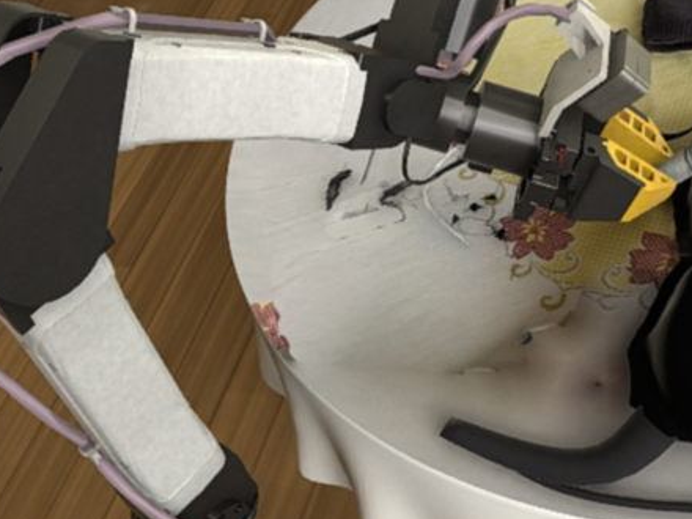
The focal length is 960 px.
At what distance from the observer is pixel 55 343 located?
0.471 meters

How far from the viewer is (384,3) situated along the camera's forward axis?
1149mm

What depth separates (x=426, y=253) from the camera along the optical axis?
2.864ft

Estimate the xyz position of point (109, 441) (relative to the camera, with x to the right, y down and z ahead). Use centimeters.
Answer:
(-13.2, 10.1, 53.5)

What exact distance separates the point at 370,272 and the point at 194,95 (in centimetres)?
42.1

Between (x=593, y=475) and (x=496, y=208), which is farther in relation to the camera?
(x=496, y=208)

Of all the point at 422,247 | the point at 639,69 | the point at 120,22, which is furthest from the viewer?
the point at 422,247

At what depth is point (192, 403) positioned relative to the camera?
1.798m

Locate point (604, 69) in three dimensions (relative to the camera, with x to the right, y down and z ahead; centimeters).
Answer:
(15.6, -11.5, 58.4)

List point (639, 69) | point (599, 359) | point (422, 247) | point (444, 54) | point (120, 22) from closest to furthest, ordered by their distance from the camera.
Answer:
1. point (120, 22)
2. point (639, 69)
3. point (444, 54)
4. point (599, 359)
5. point (422, 247)

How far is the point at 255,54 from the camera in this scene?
505mm

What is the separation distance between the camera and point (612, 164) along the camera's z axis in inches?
24.77

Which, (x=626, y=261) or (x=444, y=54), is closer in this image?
(x=444, y=54)

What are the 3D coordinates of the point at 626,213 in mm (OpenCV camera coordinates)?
(189, -32, 655)

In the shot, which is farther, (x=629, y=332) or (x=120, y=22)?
(x=629, y=332)

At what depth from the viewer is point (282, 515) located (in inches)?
62.83

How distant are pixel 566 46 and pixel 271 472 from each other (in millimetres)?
946

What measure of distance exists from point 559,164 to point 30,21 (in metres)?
0.338

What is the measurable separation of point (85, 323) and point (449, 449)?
0.353 m

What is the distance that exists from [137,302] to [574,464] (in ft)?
4.775

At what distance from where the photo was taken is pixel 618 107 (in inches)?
23.49

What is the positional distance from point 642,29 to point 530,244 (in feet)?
0.904

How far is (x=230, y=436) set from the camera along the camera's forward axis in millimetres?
1726
